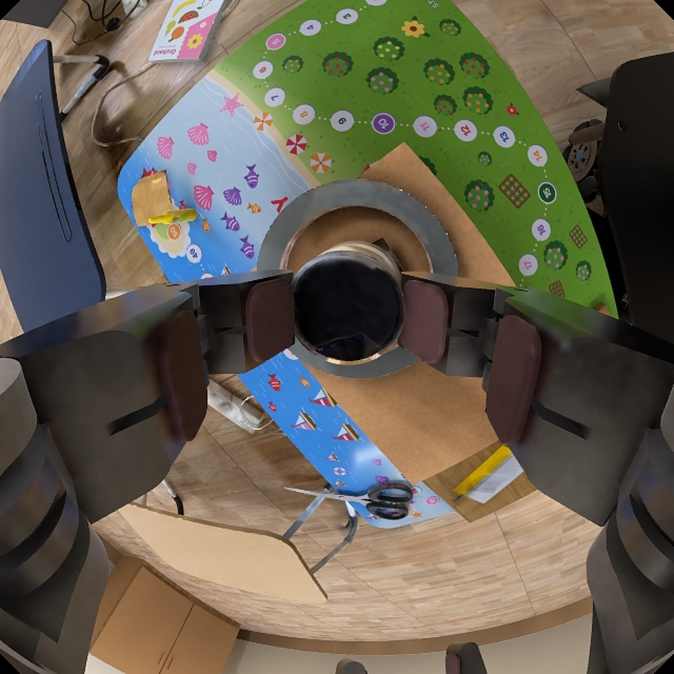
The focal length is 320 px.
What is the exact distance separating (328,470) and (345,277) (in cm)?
33.0

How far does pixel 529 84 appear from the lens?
370 mm

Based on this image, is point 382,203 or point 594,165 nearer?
point 382,203

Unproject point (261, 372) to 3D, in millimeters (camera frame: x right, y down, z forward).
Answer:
(-84, 39, 349)

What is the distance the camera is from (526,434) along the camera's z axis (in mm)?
60

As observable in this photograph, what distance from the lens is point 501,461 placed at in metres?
0.325

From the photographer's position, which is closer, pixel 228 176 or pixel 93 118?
pixel 228 176

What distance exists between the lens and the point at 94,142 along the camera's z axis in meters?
0.544

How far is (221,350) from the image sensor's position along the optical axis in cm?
10.9

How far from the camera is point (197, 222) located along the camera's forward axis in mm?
292

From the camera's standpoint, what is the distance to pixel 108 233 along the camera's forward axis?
2.093 ft

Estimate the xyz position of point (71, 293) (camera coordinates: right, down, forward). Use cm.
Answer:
(-44.6, -7.3, 40.1)

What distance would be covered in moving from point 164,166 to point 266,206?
133 mm

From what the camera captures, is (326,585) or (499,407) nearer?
(499,407)

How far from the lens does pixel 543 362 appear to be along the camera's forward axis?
56 mm

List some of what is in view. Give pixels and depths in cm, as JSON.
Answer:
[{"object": "light wooden folding desk", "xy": [251, 554], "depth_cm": 60.4}]

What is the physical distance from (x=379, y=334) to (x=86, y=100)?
100.2 centimetres

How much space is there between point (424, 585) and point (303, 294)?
1.425 m
